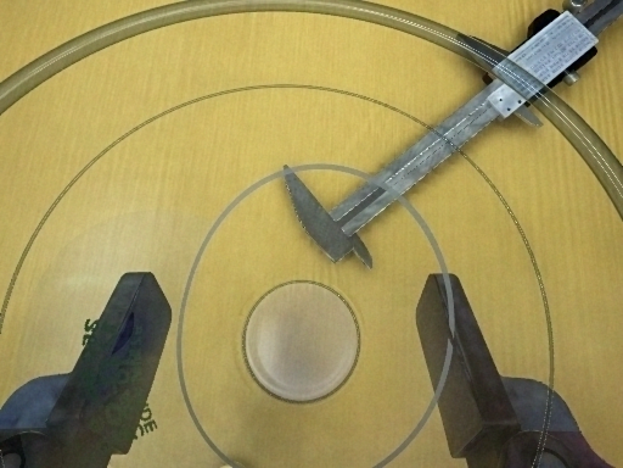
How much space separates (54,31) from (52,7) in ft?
0.050

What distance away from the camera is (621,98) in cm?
19.8

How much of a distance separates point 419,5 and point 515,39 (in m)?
0.060

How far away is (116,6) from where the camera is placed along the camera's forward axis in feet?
0.624

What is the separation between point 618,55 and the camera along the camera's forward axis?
204 mm

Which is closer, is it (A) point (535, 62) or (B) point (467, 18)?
(A) point (535, 62)

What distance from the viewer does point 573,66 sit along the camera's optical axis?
0.188m

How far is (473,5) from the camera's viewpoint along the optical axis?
0.674 ft

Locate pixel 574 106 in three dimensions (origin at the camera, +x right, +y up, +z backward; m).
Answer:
(0.150, 0.073, -0.194)

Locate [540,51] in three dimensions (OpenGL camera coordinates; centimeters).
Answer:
(12.4, 9.8, -18.4)

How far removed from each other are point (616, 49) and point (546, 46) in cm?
6.1

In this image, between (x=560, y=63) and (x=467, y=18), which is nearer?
(x=560, y=63)

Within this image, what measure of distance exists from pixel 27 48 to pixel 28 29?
0.011m

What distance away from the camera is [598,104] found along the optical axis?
19.6 centimetres

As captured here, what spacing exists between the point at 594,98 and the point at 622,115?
0.060ft

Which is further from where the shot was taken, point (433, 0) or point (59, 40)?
point (433, 0)

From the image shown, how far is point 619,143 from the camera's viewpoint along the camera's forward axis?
191 millimetres

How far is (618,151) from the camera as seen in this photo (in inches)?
7.47

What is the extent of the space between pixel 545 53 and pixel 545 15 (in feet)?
0.097

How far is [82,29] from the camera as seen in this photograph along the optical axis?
7.31 inches

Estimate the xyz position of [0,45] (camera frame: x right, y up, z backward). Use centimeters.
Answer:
(-16.5, 10.0, -18.1)
